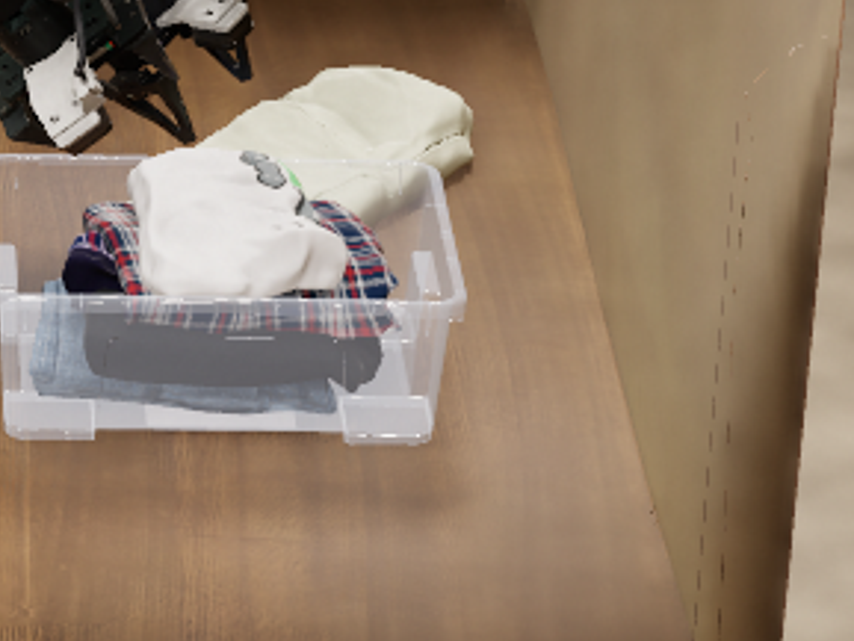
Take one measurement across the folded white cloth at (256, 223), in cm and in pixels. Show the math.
Physical size ≈ 14.9 cm
Edge pixels: (138, 223), (321, 223)
Size in the image = 321 − 138 = 183 px
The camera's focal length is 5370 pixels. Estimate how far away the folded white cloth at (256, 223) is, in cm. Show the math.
Distance = focal length × physical size ÷ size in the image = 5370 × 14.9 ÷ 183 = 437.2 cm
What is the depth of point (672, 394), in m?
4.24
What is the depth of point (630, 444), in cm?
442.8
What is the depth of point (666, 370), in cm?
427.2
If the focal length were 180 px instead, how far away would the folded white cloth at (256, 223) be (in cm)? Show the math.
Distance = focal length × physical size ÷ size in the image = 180 × 14.9 ÷ 183 = 14.7 cm
